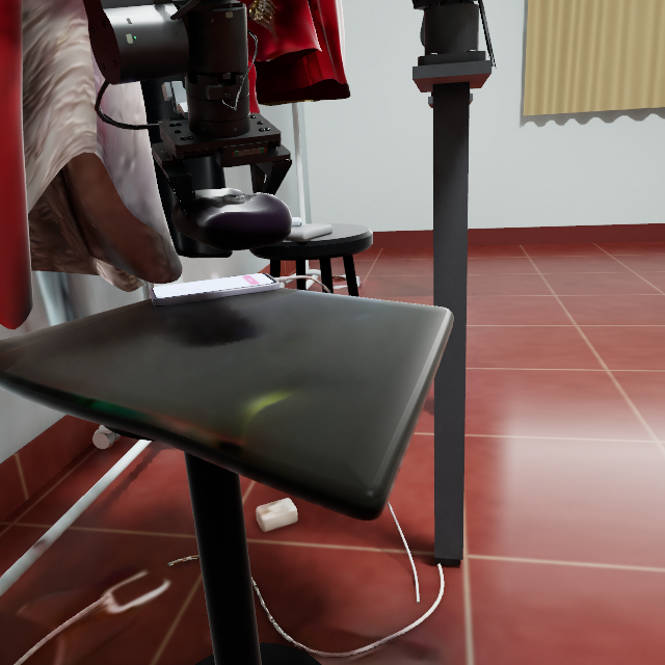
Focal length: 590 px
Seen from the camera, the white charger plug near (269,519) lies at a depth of 99.3 cm.
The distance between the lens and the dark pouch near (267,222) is 53.1 cm.
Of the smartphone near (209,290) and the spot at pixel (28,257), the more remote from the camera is the smartphone near (209,290).
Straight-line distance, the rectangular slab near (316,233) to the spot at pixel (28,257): 60.5 cm.
